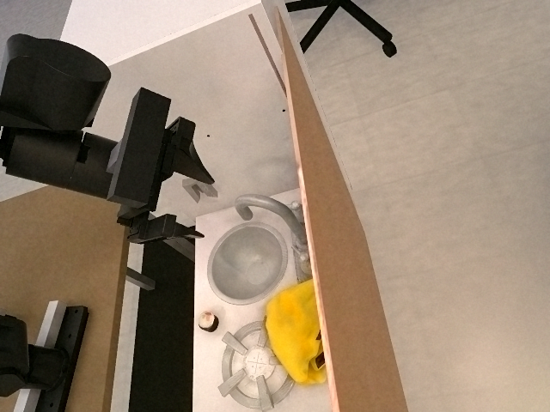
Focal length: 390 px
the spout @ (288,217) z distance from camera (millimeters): 587
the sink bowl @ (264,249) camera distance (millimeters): 771
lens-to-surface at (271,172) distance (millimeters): 704
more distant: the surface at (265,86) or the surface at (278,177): surface at (278,177)
